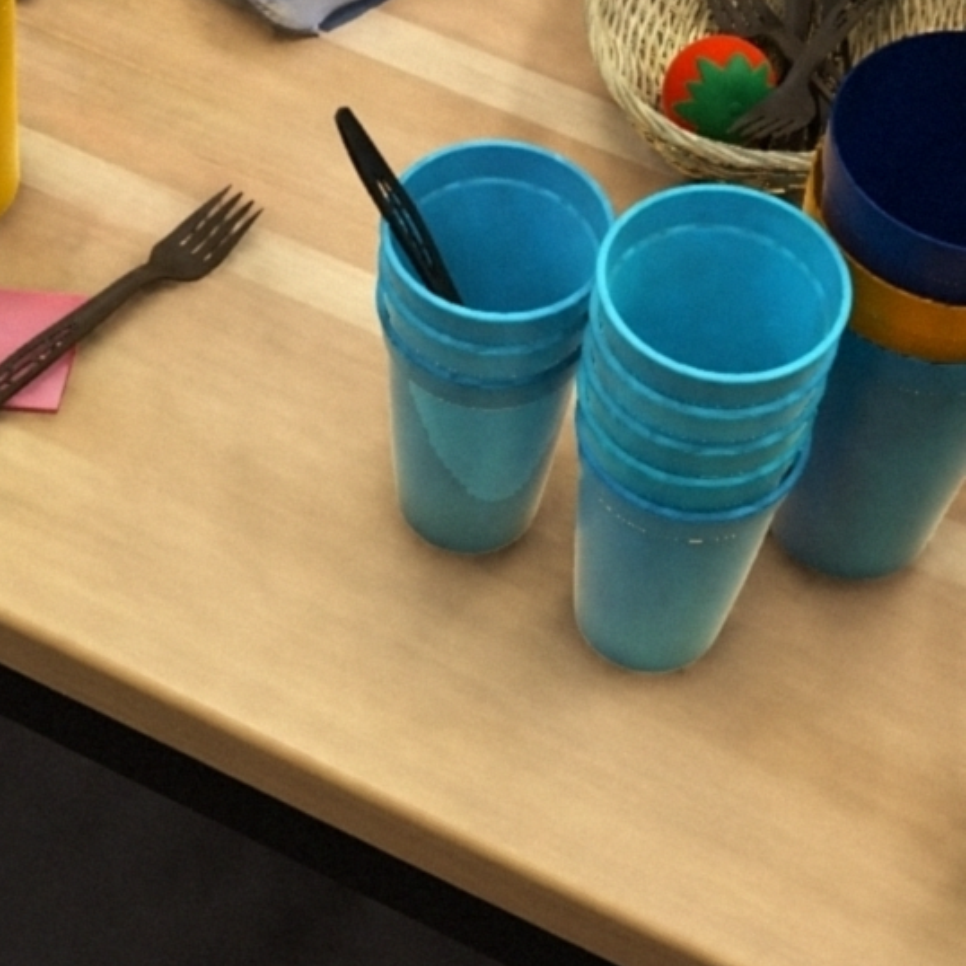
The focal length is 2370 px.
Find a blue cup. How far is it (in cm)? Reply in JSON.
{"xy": [767, 288], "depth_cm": 74.2}
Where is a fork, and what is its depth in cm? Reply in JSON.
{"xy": [356, 137], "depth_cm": 73.8}
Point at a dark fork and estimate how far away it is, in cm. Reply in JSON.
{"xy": [184, 264], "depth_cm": 93.9}
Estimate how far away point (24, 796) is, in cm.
188.8
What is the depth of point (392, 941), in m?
1.822
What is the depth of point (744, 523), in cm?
74.7
